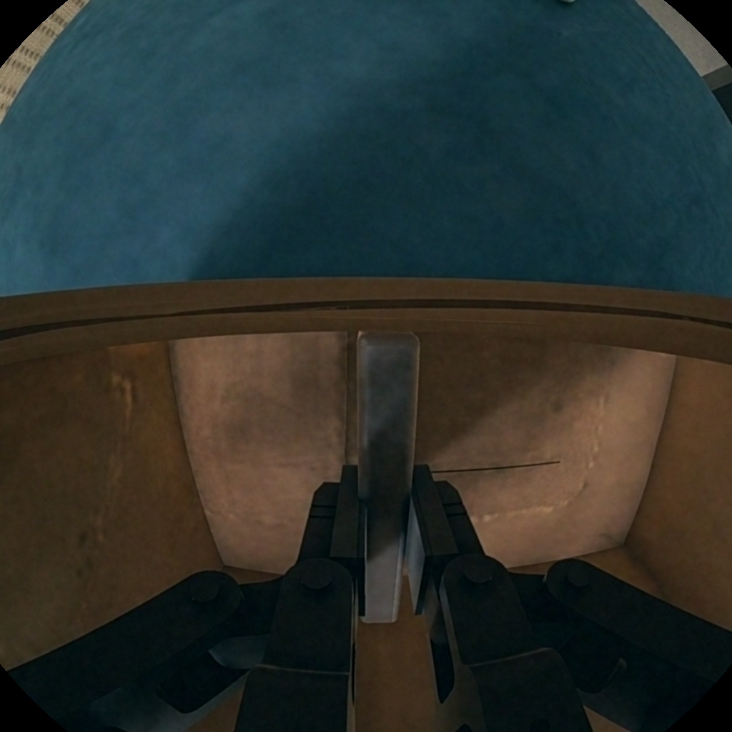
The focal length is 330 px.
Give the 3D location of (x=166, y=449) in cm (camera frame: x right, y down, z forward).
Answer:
(-7.2, 3.0, 10.0)

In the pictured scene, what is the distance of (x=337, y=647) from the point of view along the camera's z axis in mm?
33

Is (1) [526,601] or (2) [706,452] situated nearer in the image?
(1) [526,601]

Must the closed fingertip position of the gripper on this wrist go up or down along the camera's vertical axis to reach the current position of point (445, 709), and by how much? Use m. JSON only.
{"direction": "down", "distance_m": 0.017}

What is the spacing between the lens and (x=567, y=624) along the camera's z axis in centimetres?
3.5

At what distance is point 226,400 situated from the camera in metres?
0.11

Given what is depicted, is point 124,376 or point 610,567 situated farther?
point 610,567

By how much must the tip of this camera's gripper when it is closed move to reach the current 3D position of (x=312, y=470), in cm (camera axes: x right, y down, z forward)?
(-2.5, -0.1, 2.9)

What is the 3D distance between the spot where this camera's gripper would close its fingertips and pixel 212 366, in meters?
0.07

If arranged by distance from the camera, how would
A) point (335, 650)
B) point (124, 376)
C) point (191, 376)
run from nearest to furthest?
point (335, 650)
point (124, 376)
point (191, 376)

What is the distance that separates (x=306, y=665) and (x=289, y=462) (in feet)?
0.28

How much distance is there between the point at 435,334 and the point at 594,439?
8.7 centimetres

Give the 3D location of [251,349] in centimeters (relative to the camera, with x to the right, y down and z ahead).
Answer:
(-3.8, -0.5, 10.3)

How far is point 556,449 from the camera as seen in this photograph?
0.377 ft

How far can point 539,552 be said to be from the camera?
0.13 m

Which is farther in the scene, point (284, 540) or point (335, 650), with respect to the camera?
point (284, 540)

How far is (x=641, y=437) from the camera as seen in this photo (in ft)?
0.38

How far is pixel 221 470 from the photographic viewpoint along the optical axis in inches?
4.50

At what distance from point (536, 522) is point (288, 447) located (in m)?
0.12

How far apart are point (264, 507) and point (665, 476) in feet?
0.62

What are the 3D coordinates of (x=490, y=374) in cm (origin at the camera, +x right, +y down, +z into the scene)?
(4.3, 0.3, 10.7)

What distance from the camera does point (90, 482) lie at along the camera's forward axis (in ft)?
0.20

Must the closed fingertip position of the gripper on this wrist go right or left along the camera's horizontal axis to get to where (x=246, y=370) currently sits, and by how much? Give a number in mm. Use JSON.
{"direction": "left", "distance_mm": 46}

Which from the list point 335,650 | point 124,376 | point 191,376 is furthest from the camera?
point 191,376

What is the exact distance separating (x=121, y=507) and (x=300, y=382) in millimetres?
72

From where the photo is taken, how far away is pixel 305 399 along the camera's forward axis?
107 mm

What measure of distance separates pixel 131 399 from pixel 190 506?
5.5 cm
